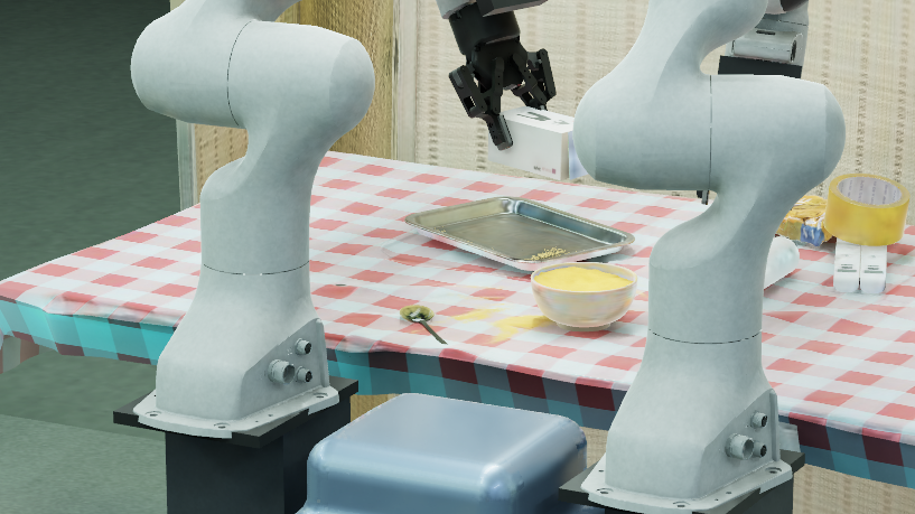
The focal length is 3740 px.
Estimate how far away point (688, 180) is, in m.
3.52
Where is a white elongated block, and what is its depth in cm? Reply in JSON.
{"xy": [856, 260], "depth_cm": 428.9}
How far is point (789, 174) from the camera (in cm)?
351.0
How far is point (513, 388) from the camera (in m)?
3.97
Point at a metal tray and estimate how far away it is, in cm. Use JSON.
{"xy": [544, 242], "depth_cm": 440.5}
